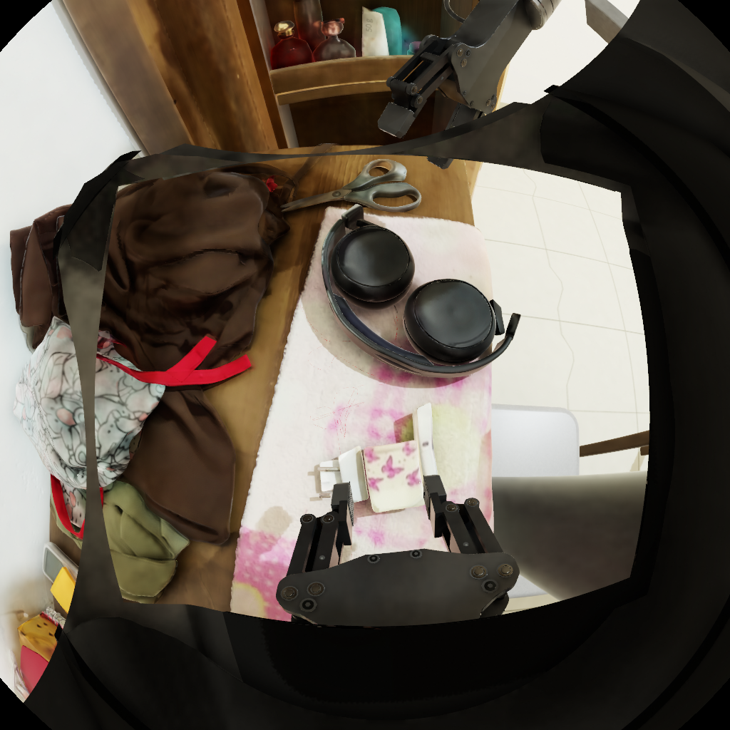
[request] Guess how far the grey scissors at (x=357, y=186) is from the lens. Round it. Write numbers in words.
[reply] Thirty-two centimetres.
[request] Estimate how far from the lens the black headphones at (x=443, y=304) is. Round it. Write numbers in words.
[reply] Twenty-four centimetres.
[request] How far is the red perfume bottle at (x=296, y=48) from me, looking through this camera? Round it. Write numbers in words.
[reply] Twenty-nine centimetres.
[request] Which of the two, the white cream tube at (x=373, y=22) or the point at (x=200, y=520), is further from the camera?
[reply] The white cream tube at (x=373, y=22).
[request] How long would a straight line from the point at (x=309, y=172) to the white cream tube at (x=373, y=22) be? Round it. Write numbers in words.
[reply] Twenty-four centimetres.
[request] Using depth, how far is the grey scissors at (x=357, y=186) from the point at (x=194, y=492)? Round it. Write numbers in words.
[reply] Thirty-two centimetres.
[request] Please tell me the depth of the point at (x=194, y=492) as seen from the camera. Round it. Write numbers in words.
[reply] Twenty-one centimetres.
